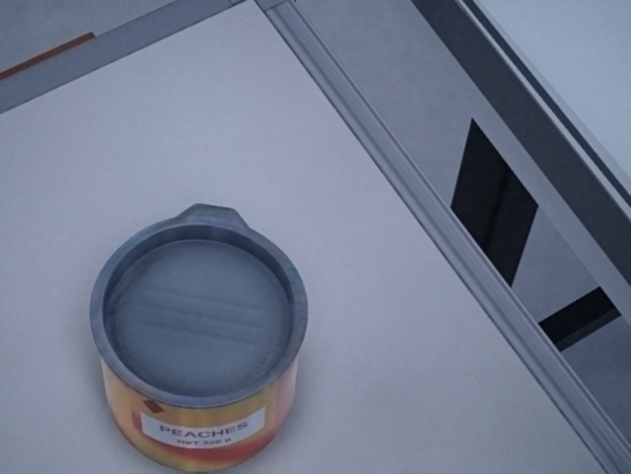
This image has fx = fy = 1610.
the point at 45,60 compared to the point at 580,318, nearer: The point at 45,60
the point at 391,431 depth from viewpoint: 55.0 cm
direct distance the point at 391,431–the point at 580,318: 64.7 cm
